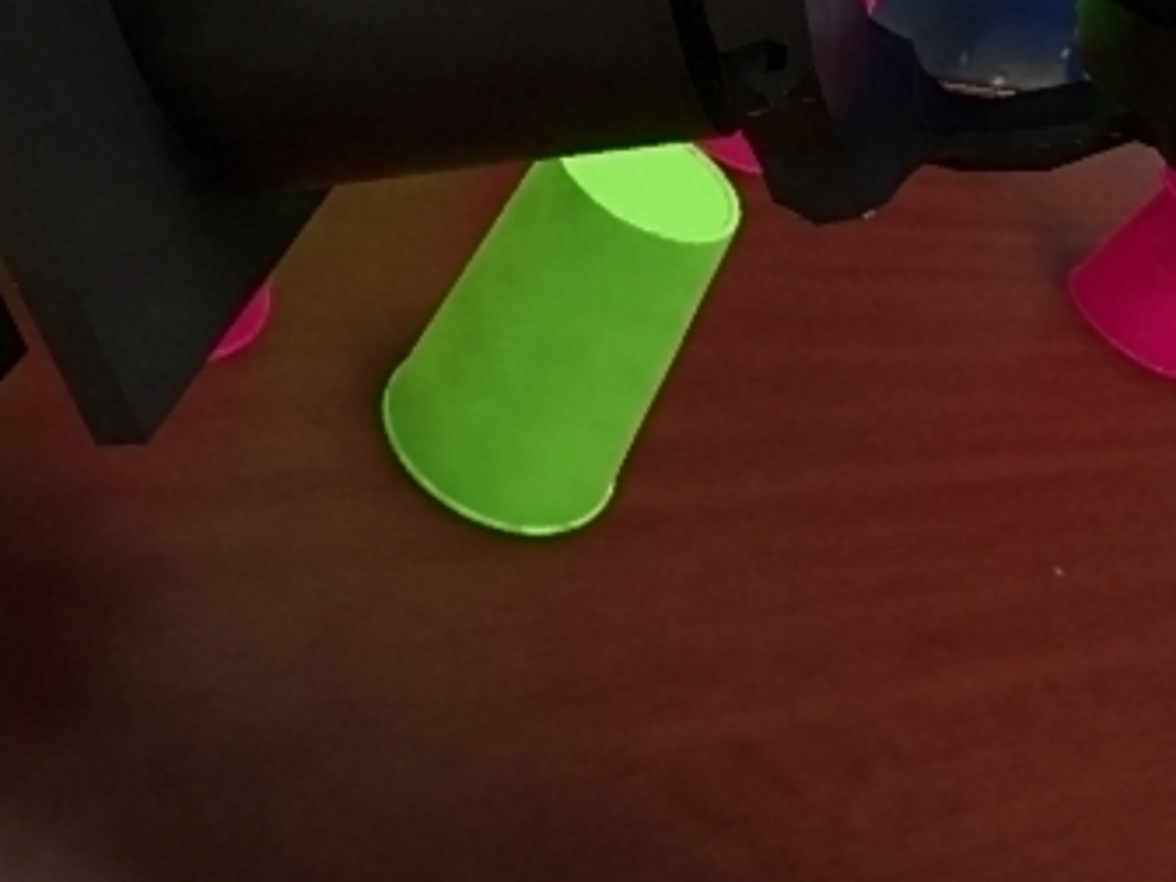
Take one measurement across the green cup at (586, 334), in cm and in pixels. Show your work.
Actual size: about 4.8 cm
Edges: (462, 275), (664, 371)
Apparent size = sqrt((664 - 462)^2 + (371 - 275)^2) = 224 px
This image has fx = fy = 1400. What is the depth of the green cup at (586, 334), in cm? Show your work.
Distance = focal length * actual size / apparent size = 1400 * 4.8 / 224 = 30.0 cm
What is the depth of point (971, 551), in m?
0.386
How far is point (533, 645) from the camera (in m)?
0.299
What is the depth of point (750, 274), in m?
0.441
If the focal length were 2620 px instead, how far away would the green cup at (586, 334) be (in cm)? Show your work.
Distance = focal length * actual size / apparent size = 2620 * 4.8 / 224 = 56.1 cm
